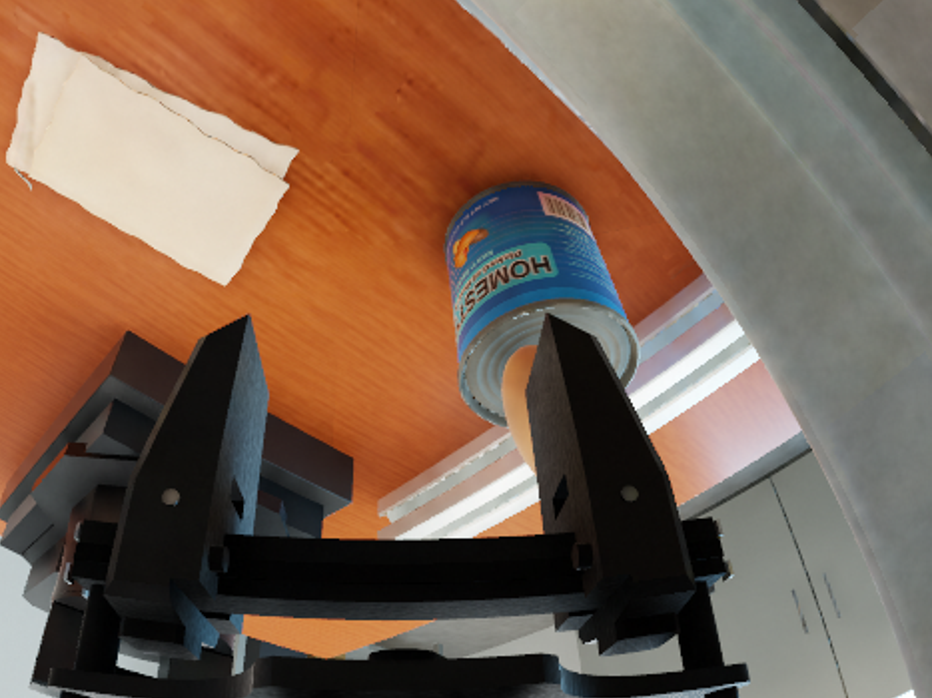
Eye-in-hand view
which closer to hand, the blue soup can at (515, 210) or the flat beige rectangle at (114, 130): the blue soup can
